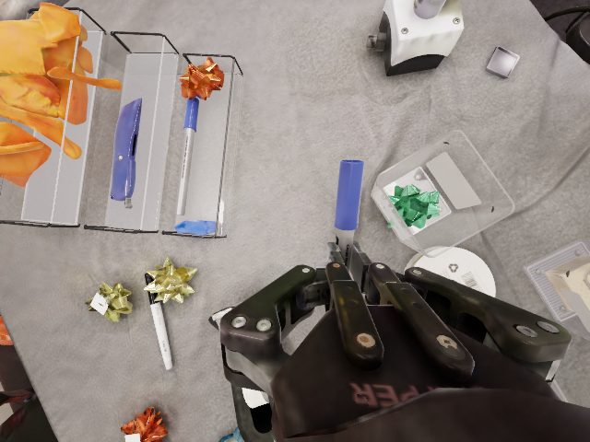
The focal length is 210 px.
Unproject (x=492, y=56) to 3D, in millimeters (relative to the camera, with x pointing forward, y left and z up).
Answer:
(285, -267, 222)

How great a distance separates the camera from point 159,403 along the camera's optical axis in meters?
0.309

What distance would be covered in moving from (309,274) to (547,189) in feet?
1.177

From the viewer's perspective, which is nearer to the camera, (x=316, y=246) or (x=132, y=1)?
(x=316, y=246)

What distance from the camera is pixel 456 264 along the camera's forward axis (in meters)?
0.260

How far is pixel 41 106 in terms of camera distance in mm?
223

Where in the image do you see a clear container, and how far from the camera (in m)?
(456, 166), 0.239 m

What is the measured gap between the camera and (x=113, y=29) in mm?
352

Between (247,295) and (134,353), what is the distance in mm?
195

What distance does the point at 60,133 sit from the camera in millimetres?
240

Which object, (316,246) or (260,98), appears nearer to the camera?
(316,246)

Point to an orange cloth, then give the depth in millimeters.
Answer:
(27, 45), 198 millimeters

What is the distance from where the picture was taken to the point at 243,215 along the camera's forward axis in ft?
1.027

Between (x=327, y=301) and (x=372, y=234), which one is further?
(x=372, y=234)

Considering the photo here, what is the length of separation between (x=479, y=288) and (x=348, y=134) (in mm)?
257

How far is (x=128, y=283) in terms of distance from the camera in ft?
1.064

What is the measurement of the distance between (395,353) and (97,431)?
19.35 inches

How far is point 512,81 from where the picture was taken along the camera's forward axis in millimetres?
286

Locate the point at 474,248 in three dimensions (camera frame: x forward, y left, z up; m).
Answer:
(0.277, -0.235, -0.036)

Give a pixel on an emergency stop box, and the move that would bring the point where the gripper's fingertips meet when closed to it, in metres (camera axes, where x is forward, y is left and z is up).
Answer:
[430, 33], offset (0.076, -0.120, 0.243)

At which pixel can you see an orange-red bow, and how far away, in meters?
[138,431], 0.278 meters
